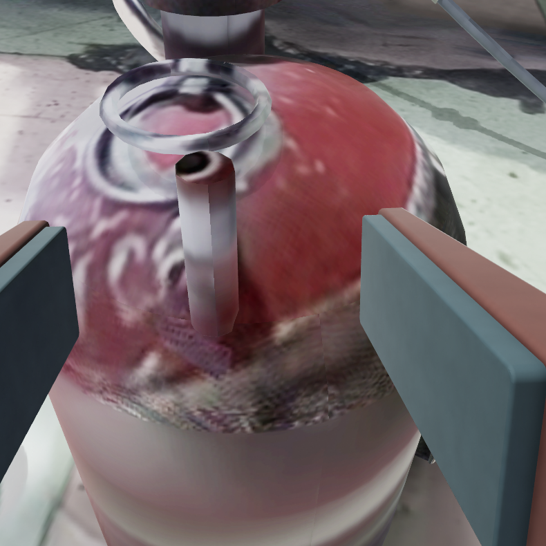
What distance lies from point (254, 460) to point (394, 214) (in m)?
0.07

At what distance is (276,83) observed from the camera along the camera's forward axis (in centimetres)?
15.1

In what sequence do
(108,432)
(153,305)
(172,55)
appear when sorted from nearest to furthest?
(153,305) < (108,432) < (172,55)

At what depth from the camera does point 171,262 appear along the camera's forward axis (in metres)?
0.13

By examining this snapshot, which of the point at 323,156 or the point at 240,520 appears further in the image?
the point at 240,520

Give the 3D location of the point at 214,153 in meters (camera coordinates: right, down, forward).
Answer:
(-0.010, -0.020, 0.107)

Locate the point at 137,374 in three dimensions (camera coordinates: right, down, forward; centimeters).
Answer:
(-2.8, 2.1, 13.3)

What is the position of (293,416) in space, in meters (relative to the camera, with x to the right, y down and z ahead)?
(0.004, 0.030, 0.135)

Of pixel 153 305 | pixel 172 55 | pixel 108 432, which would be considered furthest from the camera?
pixel 172 55

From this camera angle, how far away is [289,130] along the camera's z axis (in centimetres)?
13.8

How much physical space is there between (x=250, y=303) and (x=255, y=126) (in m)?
0.04

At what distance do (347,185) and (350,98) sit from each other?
0.03 metres

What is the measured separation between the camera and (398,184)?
14.3cm

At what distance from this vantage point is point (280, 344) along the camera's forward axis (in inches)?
5.07

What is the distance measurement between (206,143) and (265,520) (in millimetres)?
99

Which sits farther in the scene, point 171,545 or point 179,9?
point 171,545

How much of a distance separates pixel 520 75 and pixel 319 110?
0.31 meters

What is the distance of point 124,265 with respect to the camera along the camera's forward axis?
13.1 centimetres

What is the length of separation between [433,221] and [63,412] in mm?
103

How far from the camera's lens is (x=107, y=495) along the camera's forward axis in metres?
0.18

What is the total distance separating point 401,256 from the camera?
0.08m

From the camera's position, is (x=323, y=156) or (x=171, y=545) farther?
(x=171, y=545)

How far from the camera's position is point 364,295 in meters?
0.11
